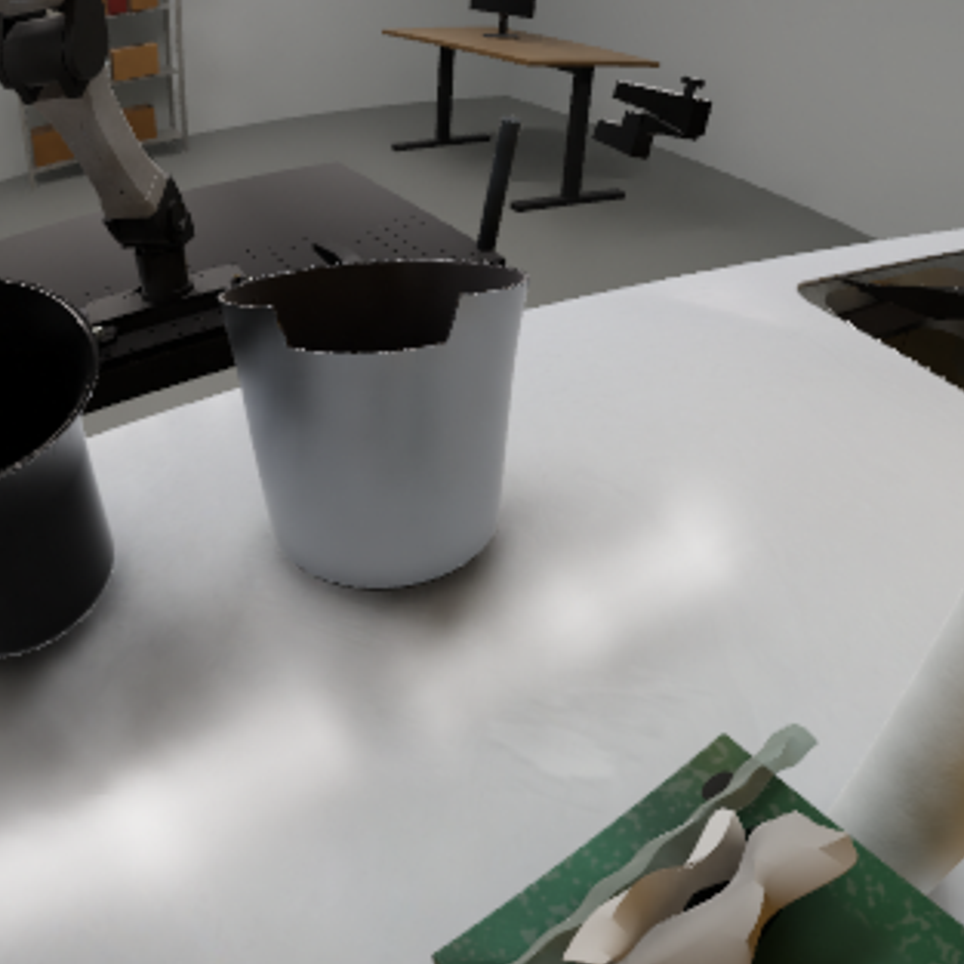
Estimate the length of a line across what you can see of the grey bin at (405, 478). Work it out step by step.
Physical size ≈ 13.8 cm
Opposite edges: (246, 425), (508, 425)
Size in pixels = 508 - 246 = 262 px
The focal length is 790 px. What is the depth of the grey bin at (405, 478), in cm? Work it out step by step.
Depth = focal length * physical size / size in pixels = 790 * 13.8 / 262 = 41.6 cm
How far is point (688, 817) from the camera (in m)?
0.219
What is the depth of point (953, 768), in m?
0.240
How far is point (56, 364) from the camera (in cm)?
37.0
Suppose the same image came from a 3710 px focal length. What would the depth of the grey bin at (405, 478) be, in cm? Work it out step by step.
Depth = focal length * physical size / size in pixels = 3710 * 13.8 / 262 = 195.4 cm
